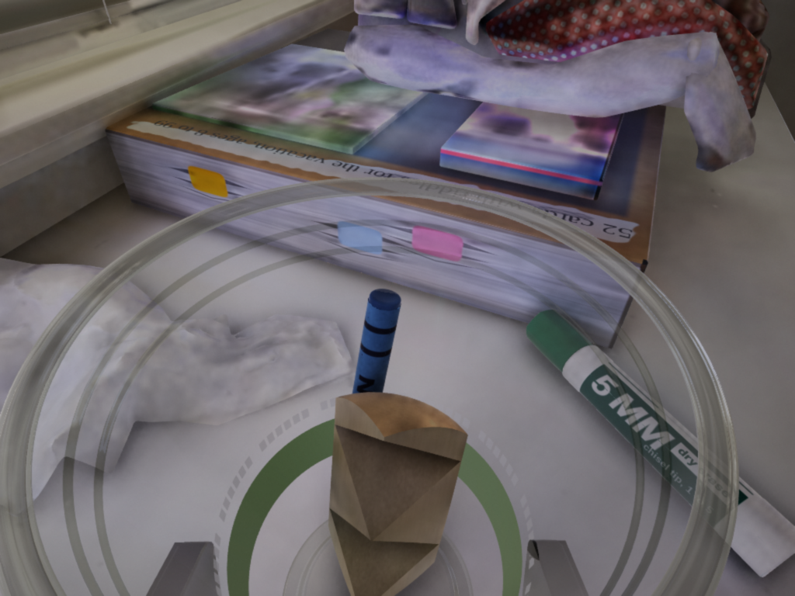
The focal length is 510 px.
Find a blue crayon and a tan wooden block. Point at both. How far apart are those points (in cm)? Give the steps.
Blue crayon: at (370, 375), depth: about 12.3 cm
Tan wooden block: at (404, 449), depth: about 12.3 cm
Offset across the image: about 2.0 cm
Depth offset = 12.3 - 12.3 = 0.0 cm
Total distance = sqrt(offset across the image^2 + depth offset^2) = sqrt(2.0^2 + 0.0^2) = 2.0 cm
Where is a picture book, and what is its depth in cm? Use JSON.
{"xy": [273, 82], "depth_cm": 33.8}
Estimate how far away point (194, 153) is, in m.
0.269
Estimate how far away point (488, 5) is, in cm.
27.2
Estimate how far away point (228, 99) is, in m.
0.313
